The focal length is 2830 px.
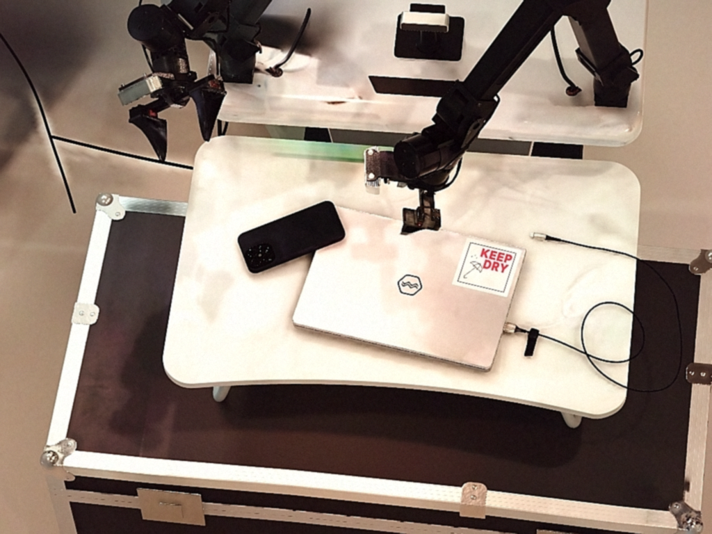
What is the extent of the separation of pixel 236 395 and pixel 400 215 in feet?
1.30

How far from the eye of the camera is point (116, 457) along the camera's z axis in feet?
14.85

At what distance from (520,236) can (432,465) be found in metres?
0.39

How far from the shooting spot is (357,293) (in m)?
4.43

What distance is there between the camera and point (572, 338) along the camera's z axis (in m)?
4.40

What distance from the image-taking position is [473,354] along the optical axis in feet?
14.33

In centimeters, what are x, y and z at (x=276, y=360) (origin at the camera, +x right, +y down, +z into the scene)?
(-12.4, 14.5, 440.1)

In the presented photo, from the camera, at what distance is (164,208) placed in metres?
4.77

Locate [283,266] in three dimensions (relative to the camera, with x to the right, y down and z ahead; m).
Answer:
(-0.115, -0.001, 4.491)

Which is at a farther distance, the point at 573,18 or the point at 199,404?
the point at 199,404

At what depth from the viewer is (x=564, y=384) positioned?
4.36 m

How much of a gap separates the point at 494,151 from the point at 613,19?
365 mm

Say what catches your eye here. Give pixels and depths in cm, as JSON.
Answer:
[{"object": "black phone", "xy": [271, 243], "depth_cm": 449.0}, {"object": "silver laptop", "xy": [371, 295], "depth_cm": 443.1}]

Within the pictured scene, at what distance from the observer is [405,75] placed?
180.54 inches

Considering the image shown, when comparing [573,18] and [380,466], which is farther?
[380,466]

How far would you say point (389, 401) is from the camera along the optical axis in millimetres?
4566

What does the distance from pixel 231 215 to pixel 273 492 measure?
450 millimetres
